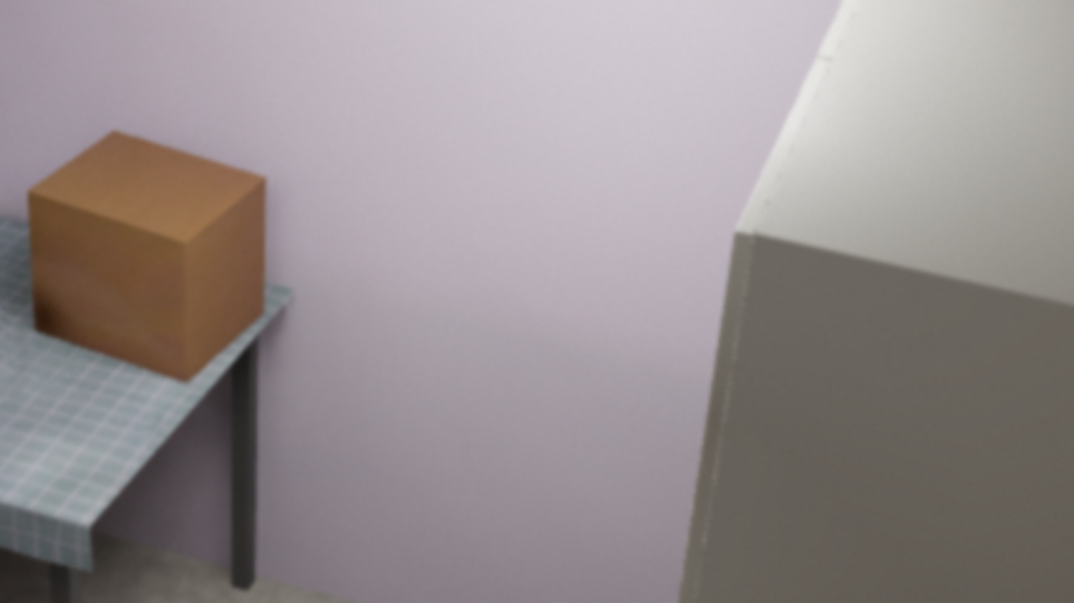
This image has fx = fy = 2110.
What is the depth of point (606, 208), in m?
3.81
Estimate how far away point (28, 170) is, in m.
4.16
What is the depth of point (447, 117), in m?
3.81
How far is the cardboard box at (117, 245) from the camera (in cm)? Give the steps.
Actual span ≈ 45.7 cm
Endpoints: (28, 218), (264, 291)
Span in pixels = √((264 − 28)² + (291 − 218)²) = 247 px
Depth = focal length × actual span ÷ span in pixels = 2110 × 45.7 ÷ 247 = 390.4 cm
